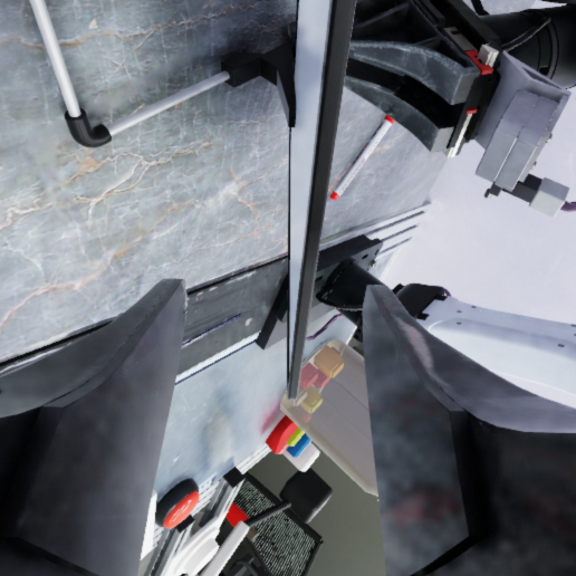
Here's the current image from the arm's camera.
For the fingertips to be even with the whiteboard stand @ (261, 65), the arm must advance 214 millimeters.
From the end effector fingertips to the whiteboard @ (329, 27) it is 67 millimeters.
Right now, the spot at (30, 53) is 176 millimeters from the gripper tips.
The side of the gripper that the whiteboard stand @ (261, 65) is on is the left.
